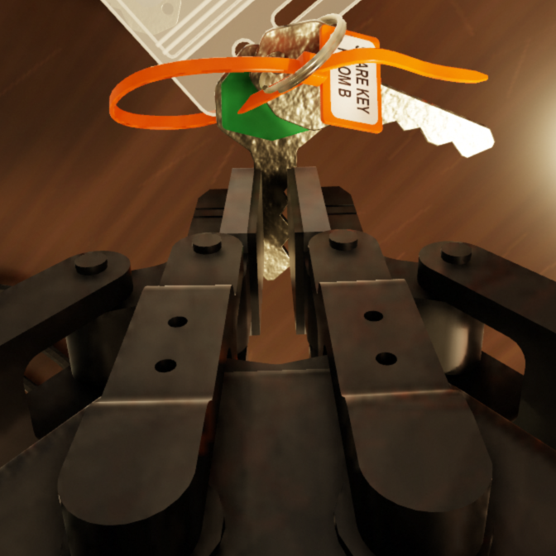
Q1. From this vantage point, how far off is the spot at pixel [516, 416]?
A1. ~10.7 centimeters

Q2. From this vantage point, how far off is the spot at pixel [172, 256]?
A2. ~11.4 centimeters

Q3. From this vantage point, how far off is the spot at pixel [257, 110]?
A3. ~14.4 centimeters

